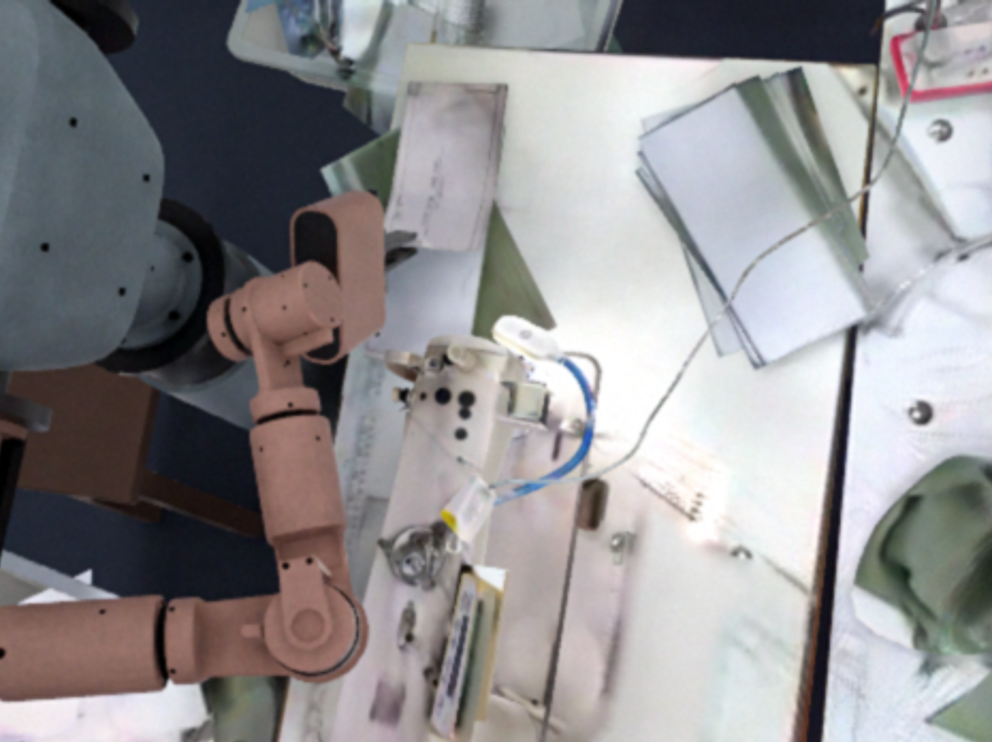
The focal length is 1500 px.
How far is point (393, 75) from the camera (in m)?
2.033
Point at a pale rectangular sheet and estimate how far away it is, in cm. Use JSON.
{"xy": [457, 180], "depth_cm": 168.8}
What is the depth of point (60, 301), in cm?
121.6
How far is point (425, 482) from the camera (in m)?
1.382
